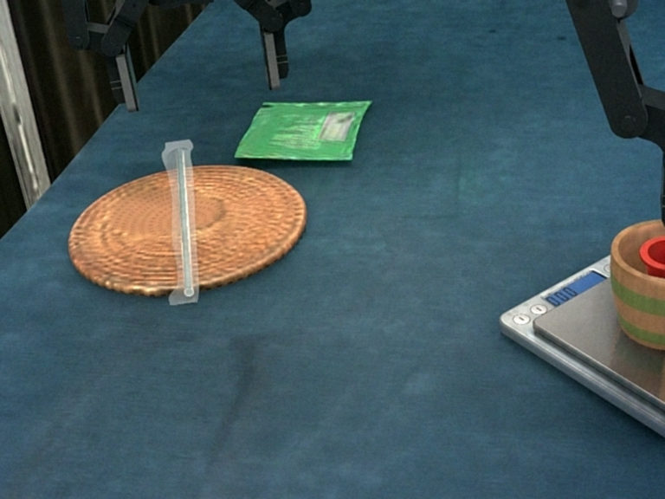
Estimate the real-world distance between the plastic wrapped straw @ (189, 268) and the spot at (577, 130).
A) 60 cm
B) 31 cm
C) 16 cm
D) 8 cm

B)

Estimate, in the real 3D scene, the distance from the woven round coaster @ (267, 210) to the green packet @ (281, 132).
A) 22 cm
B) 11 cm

B)

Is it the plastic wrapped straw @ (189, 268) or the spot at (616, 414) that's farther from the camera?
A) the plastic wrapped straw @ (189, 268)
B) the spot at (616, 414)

A)

